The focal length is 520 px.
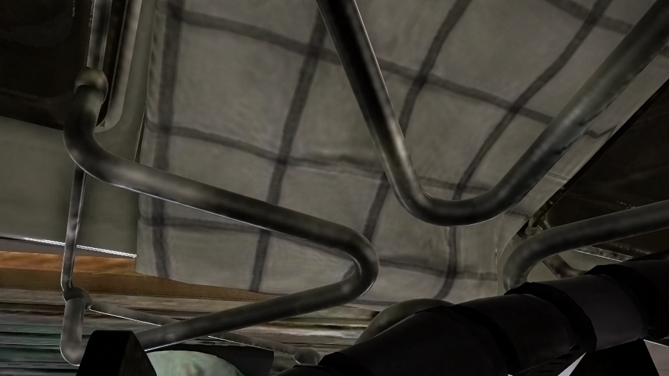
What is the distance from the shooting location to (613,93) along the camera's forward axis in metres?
0.109

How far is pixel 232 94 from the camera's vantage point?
156 mm

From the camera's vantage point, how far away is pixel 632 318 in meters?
0.075

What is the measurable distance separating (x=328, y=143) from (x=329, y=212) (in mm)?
30

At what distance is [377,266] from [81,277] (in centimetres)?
45.8

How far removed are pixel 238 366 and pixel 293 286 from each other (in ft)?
1.271

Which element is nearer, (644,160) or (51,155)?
(51,155)

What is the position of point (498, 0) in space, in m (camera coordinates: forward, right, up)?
(0.150, 0.047, 0.054)

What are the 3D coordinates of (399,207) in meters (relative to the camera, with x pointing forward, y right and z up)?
(0.189, 0.023, -0.007)

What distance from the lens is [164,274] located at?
206 millimetres

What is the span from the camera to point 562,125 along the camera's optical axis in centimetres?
11.7

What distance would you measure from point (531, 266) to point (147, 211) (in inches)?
5.02

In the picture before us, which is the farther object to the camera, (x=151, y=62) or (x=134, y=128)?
(x=134, y=128)

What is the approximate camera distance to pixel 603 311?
73mm

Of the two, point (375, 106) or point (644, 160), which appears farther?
point (644, 160)

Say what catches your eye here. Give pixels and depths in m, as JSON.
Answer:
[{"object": "grate", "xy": [108, 170], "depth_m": 0.124}]

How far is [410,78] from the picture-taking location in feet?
0.547

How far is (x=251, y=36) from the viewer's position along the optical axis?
144mm
